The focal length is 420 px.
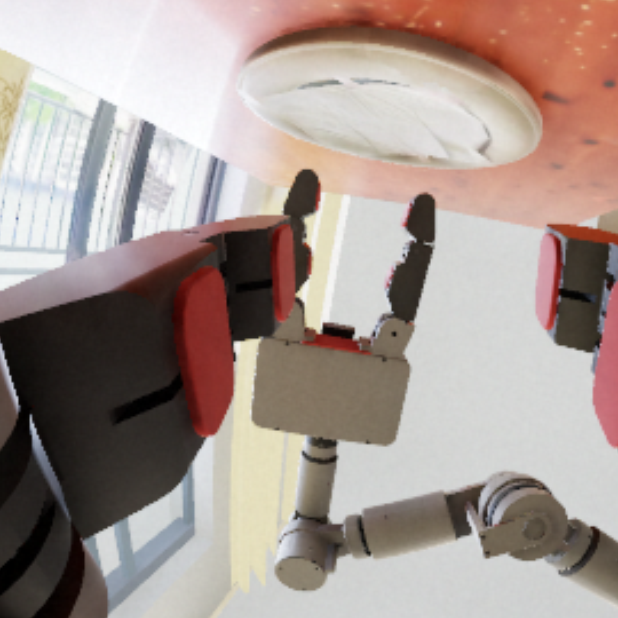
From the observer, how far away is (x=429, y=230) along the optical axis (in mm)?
434

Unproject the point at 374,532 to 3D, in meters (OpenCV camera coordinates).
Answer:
(0.066, 0.269, 0.450)

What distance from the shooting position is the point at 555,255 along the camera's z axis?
119 mm

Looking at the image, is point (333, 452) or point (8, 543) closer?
point (8, 543)

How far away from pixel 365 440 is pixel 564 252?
0.404m

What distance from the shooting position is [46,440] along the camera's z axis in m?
0.057

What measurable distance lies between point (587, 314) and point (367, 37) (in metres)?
0.174

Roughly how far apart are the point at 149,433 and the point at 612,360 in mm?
95

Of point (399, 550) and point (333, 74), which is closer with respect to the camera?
point (333, 74)

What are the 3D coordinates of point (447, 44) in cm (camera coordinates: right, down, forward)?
(6.6, -14.2, 18.2)

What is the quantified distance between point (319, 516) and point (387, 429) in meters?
0.158

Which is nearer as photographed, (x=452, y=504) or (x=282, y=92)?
(x=282, y=92)

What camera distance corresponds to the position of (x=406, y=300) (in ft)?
1.470

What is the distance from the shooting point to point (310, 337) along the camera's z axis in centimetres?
46.3

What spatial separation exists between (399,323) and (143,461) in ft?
1.328

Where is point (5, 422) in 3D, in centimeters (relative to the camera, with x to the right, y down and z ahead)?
(-3.6, 1.3, 3.9)

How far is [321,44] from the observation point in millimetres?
197

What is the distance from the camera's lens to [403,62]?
19.2 cm

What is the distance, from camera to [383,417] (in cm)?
47.3

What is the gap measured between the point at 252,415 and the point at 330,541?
19.1cm

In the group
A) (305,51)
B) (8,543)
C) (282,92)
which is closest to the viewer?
(8,543)

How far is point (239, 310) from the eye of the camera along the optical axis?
0.142m

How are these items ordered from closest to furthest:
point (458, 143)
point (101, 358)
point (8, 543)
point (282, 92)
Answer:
1. point (8, 543)
2. point (101, 358)
3. point (282, 92)
4. point (458, 143)
